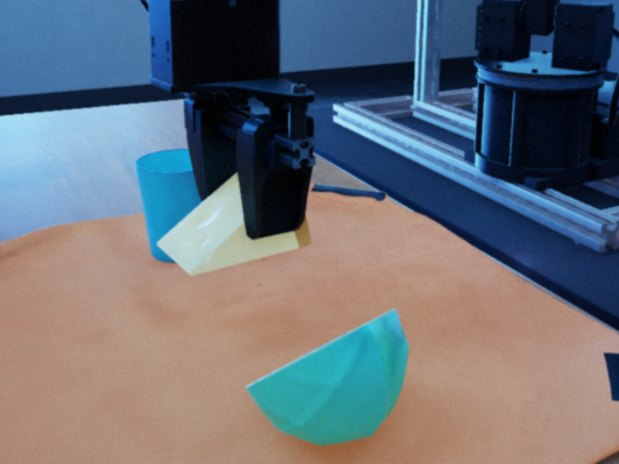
viewer distance to the green half fruit (cm) ... 23
